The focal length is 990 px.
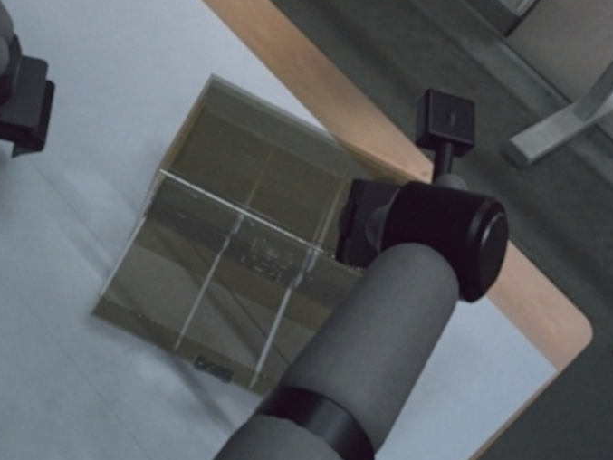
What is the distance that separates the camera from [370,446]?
0.47 meters

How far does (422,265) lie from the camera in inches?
21.07

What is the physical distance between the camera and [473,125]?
73.8 cm

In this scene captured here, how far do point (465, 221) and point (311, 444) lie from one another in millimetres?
166

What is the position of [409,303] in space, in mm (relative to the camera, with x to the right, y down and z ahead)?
(54, 39, 517)

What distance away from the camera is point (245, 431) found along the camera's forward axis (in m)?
0.46

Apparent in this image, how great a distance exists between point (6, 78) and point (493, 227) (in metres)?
0.39

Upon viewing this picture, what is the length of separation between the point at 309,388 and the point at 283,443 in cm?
3.7

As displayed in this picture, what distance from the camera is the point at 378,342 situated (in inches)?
19.52

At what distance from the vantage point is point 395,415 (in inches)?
19.43

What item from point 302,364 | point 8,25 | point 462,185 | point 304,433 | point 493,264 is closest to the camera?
point 304,433

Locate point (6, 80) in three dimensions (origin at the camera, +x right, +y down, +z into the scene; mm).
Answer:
(-225, -112, 737)

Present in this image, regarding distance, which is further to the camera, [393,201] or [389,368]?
[393,201]

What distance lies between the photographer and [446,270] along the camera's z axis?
0.54 meters

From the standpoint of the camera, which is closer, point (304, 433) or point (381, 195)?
point (304, 433)

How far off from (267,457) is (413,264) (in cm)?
14.5

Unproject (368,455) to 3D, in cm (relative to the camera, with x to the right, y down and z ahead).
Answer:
(2.9, 10.7, 47.1)

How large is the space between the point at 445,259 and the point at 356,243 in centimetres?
18.6

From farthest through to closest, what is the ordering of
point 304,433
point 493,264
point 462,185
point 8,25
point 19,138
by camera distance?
point 19,138 > point 8,25 > point 462,185 > point 493,264 > point 304,433

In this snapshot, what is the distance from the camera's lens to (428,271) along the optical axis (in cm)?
53.4

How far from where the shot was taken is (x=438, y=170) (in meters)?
0.72

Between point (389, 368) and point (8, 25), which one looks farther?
point (8, 25)

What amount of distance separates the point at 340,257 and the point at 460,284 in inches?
8.51
